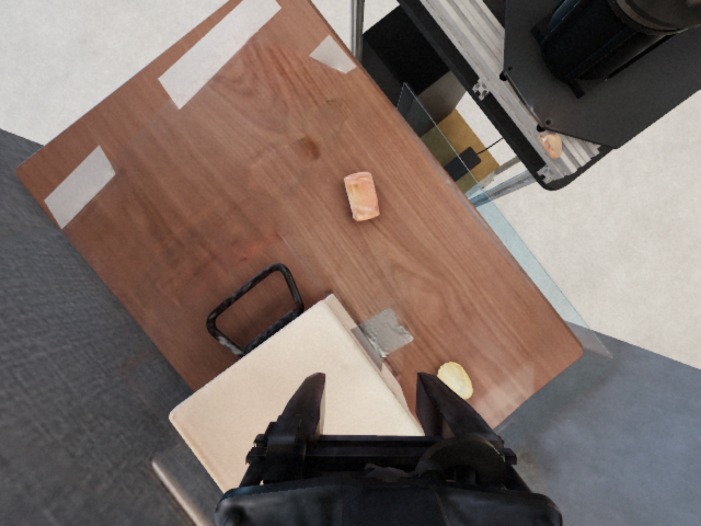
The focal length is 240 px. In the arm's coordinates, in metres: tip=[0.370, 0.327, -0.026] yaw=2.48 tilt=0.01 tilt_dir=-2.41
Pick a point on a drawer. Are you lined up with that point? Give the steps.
Drawer: at (278, 267)
Spot straight below the gripper: (366, 364)
Error right in the picture ≈ -0.081 m
Error up in the picture ≈ 0.069 m
Picture right, in the arm's axes = (cos(yaw), sin(yaw)) = (cos(2.48), sin(2.48)) = (-0.789, 0.614)
Picture up, in the arm's axes = (-sin(yaw), cos(yaw)) = (-0.614, -0.789)
Move = error right × picture right + error up × picture up = -0.081 × (-0.789, 0.614) + 0.069 × (-0.614, -0.789) = (0.022, -0.104) m
New position = tip + move = (0.370, 0.327) + (0.022, -0.104) = (0.392, 0.223) m
Distance to move = √(0.022² + (-0.104)²) = 0.106 m
Lined up (within 0.02 m)? 0.106 ≥ 0.02, so no
